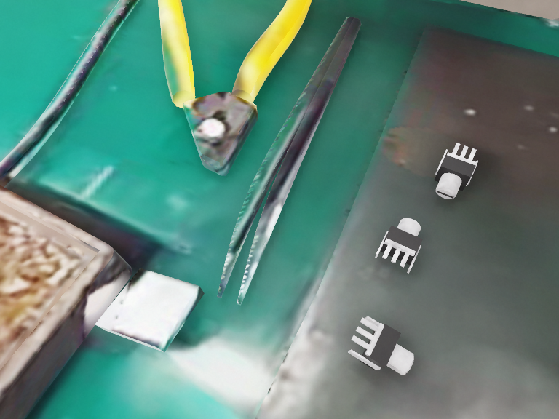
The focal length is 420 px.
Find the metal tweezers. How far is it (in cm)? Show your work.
Pixel: (290, 150)
Endpoints: (269, 149), (301, 163)
Apparent size = √((301 - 269)² + (163 - 149)²) = 35 px
True size ≈ 1.2 cm
Distance from the camera = focal length × true size / apparent size = 420 × 1.2 / 35 = 14.4 cm
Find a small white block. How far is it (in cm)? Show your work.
Pixel: (140, 319)
Endpoints: (129, 338), (171, 277)
Apparent size = √((171 - 129)² + (338 - 277)²) = 74 px
True size ≈ 2.0 cm
Distance from the camera = focal length × true size / apparent size = 420 × 2.0 / 74 = 11.4 cm
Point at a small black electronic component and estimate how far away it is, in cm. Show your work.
Pixel: (378, 348)
Endpoints: (373, 369), (393, 328)
Apparent size = √((393 - 373)² + (369 - 328)²) = 46 px
True size ≈ 1.2 cm
Distance from the camera = focal length × true size / apparent size = 420 × 1.2 / 46 = 11.0 cm
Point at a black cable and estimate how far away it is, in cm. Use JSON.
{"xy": [62, 100], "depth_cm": 16.6}
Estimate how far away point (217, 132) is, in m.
0.150
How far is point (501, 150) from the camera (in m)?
0.145
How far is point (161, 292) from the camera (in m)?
0.122
